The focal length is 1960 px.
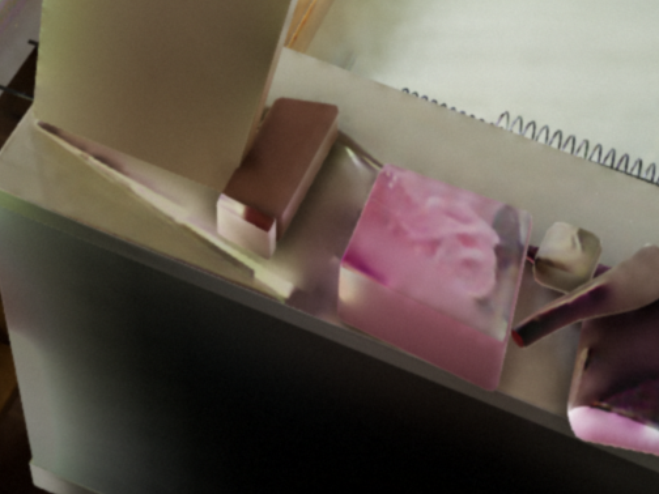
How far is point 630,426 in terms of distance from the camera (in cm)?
77.0

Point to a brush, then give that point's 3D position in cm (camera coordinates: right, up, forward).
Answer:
[636, 286], at (12.3, -1.6, 78.1)

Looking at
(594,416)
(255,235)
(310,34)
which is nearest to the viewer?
(594,416)

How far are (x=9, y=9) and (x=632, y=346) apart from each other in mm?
529

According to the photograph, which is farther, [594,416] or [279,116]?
[279,116]

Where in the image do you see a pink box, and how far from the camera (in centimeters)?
(456, 250), 79.4 centimeters

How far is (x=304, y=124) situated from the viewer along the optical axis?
0.850 m

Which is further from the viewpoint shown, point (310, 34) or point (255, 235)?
point (310, 34)

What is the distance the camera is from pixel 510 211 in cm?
80.5

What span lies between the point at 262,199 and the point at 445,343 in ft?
0.337

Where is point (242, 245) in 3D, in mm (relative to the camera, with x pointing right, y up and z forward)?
(-37, 1, 840)

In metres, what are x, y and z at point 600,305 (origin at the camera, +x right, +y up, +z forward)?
(0.108, -0.023, 0.780)

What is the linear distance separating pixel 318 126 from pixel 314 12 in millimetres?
392

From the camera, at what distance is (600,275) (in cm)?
78.8

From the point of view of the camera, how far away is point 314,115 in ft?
2.798

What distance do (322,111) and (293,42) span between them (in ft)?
1.183

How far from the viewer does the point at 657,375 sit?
0.782 meters

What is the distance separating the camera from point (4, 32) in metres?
1.173

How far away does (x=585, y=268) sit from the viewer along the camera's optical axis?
0.785 m
